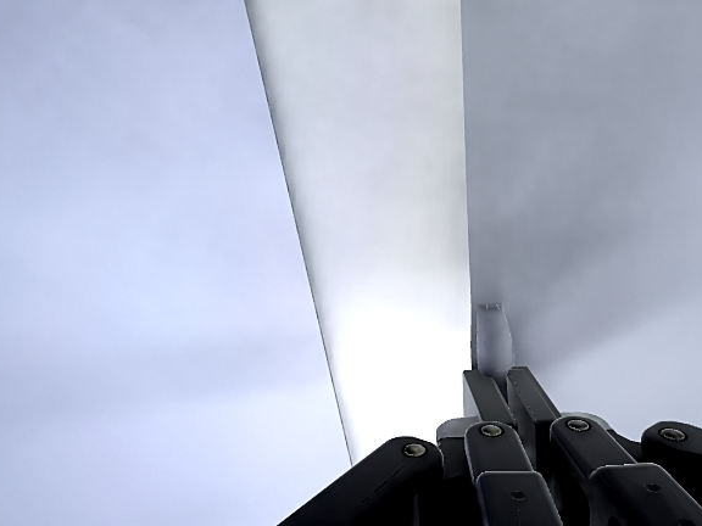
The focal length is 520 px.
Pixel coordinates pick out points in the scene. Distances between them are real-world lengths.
Operator: Judging from the image, how far is pixel (580, 107) from pixel (51, 206)? Roughly is fine.
Robot: 8in.
Operator: Which one's further back, pixel (580, 107) or pixel (132, 390)?
Robot: Pixel (132, 390).
Operator: Estimate the depth separation of pixel (534, 313) relative to pixel (390, 514). Roughly is fine.
Robot: 2in.
Operator: quick q: pixel (518, 26) under 8in from the cam? Answer yes or no.
Robot: Yes.
Operator: Distance of pixel (51, 206) from the lens? Roughly is fine.
Robot: 8in.
